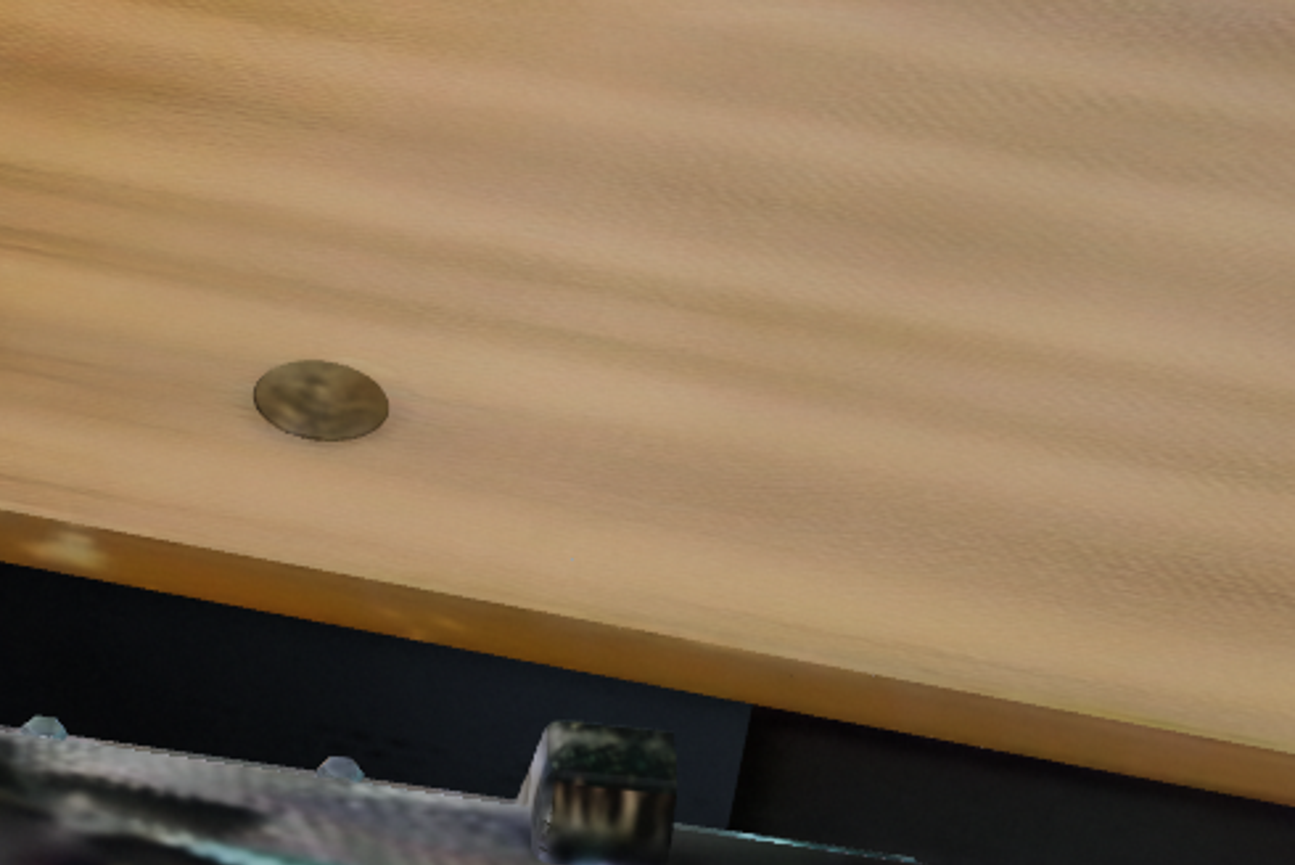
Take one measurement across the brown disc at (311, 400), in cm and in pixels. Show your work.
Actual size ≈ 5.1 cm
Opposite edges: (253, 400), (388, 400)
Size in pixels = 388 - 253 = 135 px
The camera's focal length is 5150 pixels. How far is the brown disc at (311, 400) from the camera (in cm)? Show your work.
Depth = focal length × actual size / size in pixels = 5150 × 5.1 / 135 = 194.6 cm
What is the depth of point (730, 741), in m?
1.88
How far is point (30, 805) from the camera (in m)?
1.37
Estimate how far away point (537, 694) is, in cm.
187.7
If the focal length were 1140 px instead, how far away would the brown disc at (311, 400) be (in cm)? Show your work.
Depth = focal length × actual size / size in pixels = 1140 × 5.1 / 135 = 43.1 cm
